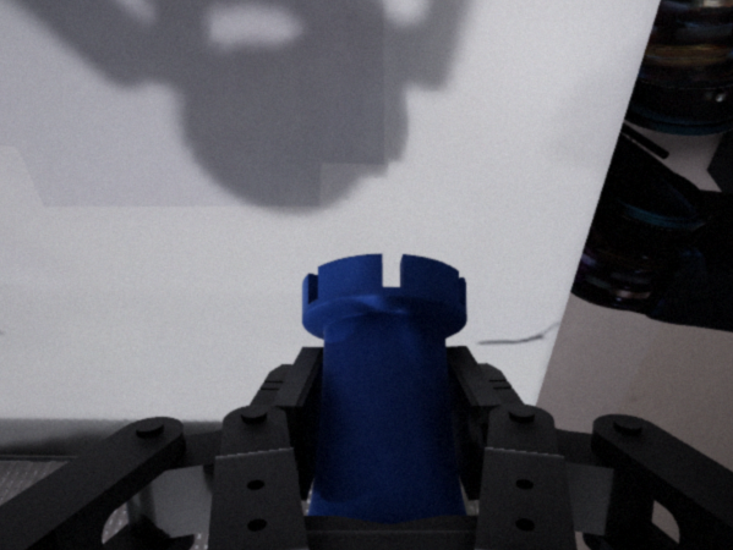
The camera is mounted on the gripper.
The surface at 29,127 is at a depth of 198 mm.
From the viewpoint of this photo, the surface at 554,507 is 79 mm away.
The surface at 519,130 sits 192 mm from the camera.
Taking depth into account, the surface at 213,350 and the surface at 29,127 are 117 mm apart.
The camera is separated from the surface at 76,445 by 327 mm.
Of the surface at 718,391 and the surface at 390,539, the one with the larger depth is the surface at 718,391.
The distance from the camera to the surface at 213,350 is 270 mm.
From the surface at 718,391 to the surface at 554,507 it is 1657 mm.
